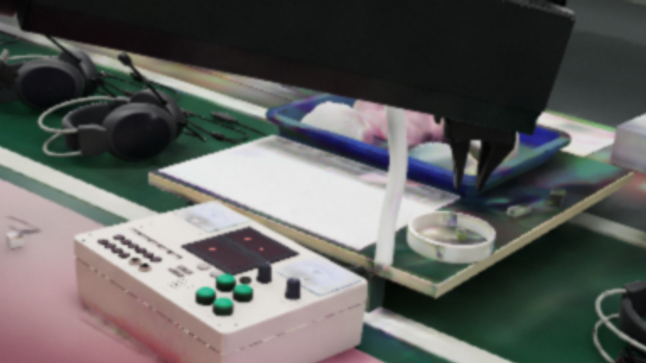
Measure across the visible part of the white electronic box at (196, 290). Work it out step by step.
Actual size ≈ 28.2 cm
Endpoints: (74, 236), (336, 352)
Size in the image = sqrt((336 - 74)^2 + (352 - 236)^2) = 287 px
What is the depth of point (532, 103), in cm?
67.1
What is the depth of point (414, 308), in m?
1.119
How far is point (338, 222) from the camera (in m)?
1.141
